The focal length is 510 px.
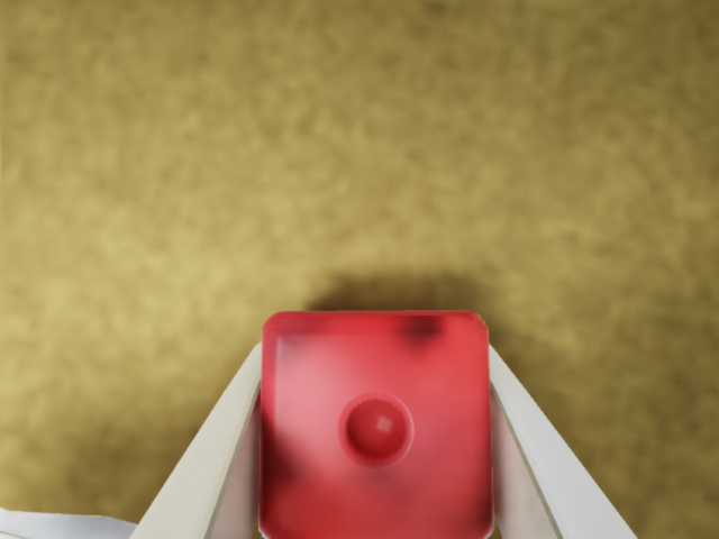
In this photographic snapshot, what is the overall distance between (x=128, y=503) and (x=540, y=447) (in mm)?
87

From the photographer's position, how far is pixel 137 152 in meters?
0.112

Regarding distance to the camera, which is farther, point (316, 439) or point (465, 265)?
point (465, 265)

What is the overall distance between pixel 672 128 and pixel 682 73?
0.52 inches

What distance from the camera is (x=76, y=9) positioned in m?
0.114

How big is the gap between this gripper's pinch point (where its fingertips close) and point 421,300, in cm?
2.4

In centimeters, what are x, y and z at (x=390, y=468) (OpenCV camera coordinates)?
(0.4, 2.9, 7.3)

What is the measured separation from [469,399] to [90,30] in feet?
0.369

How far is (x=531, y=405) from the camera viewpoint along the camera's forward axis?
0.073m

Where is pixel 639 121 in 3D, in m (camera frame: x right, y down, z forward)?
(0.064, -0.034, 0.115)

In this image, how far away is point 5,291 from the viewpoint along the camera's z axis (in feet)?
0.358

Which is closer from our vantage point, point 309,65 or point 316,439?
point 316,439

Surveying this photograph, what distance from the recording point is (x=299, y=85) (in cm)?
11.4

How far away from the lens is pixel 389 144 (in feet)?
0.373

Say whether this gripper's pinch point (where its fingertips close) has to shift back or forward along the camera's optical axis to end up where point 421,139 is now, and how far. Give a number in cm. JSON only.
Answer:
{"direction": "forward", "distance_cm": 1.9}

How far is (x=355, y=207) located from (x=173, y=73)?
5.1 centimetres

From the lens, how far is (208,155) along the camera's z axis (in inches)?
4.42

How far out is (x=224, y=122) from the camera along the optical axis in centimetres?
11.3

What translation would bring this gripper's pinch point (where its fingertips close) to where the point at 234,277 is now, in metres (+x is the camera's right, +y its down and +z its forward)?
(-0.030, -0.019, 0.015)

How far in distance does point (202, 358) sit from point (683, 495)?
10.8 cm

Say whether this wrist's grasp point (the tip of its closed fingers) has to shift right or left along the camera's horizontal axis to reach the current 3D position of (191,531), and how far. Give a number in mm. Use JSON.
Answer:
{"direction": "left", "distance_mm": 20}

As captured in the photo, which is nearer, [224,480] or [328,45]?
[224,480]

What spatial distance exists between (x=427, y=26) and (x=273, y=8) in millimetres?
35

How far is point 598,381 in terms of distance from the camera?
0.111 meters

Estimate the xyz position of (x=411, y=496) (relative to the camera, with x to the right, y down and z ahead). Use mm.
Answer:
(8, 33, 73)
